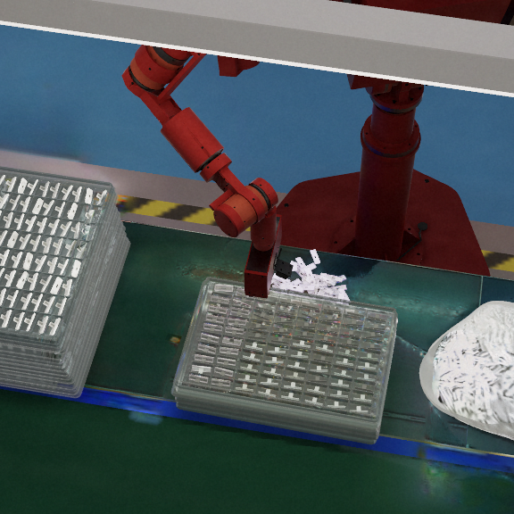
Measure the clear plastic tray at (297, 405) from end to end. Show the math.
Actual size ≈ 38.7 cm
Edges: (188, 331), (388, 366)
Apparent size = √((388 − 188)² + (366 − 331)²) = 203 px
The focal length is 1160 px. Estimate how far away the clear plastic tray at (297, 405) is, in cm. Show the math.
Depth = focal length × actual size / apparent size = 1160 × 38.7 / 203 = 221.1 cm
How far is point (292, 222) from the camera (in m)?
3.208
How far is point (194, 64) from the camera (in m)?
1.921
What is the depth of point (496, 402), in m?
2.224
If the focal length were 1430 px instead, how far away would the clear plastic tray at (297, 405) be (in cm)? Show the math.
Depth = focal length × actual size / apparent size = 1430 × 38.7 / 203 = 272.6 cm
